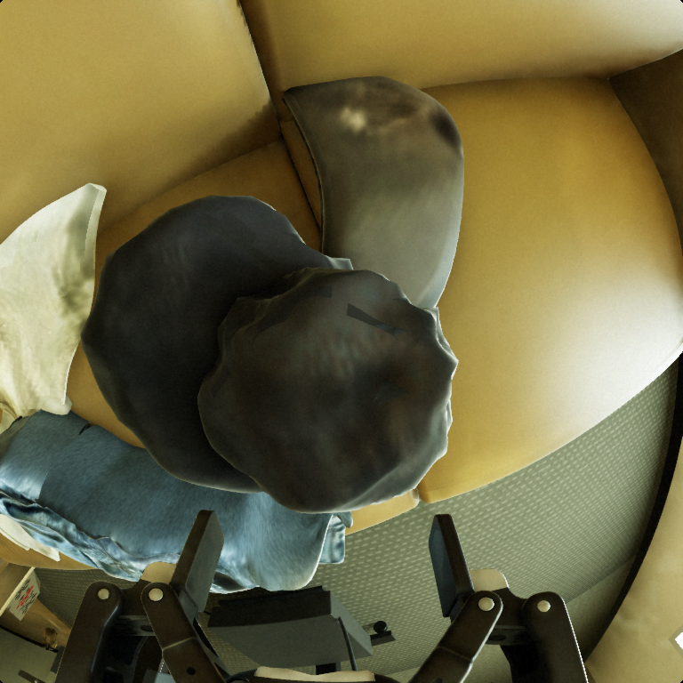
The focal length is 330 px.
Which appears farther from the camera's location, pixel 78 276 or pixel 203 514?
pixel 78 276

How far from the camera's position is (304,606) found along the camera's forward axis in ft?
2.624

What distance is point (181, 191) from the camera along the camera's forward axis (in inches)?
12.73

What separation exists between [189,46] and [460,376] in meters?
0.364

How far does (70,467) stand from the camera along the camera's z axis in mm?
236

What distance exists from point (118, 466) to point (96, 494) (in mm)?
51

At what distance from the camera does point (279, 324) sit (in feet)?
0.449

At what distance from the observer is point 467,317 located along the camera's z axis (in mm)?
318

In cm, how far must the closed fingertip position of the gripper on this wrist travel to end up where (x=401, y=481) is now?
5.6

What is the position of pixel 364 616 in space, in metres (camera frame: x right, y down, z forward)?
(0.094, 1.141, 1.042)

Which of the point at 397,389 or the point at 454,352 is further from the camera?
the point at 454,352

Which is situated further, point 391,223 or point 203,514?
point 391,223

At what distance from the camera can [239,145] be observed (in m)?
0.299

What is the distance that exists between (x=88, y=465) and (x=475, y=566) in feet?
4.286

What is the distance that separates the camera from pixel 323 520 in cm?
31.5

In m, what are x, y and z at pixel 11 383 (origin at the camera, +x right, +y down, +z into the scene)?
(-0.387, 0.050, 0.248)

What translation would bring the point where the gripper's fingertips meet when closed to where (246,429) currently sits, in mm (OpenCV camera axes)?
(-37, -29, 19)

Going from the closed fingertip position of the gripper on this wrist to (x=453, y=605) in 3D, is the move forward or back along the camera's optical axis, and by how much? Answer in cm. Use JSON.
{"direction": "back", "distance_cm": 4.8}

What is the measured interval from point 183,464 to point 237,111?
0.277m

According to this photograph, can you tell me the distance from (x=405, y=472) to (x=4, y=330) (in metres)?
0.410

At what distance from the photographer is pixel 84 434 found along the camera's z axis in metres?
0.290

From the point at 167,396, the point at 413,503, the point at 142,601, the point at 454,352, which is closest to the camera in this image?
the point at 142,601

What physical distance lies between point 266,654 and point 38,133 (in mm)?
1482

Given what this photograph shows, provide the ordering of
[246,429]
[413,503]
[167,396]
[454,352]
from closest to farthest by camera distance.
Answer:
[246,429] < [167,396] < [454,352] < [413,503]

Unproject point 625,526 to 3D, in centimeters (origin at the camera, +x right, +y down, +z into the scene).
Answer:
(148.5, 96.4, 108.4)

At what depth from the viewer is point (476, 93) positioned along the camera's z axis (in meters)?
0.297

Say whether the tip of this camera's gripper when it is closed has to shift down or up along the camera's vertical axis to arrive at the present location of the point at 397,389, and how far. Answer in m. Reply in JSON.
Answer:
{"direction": "up", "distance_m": 0.048}
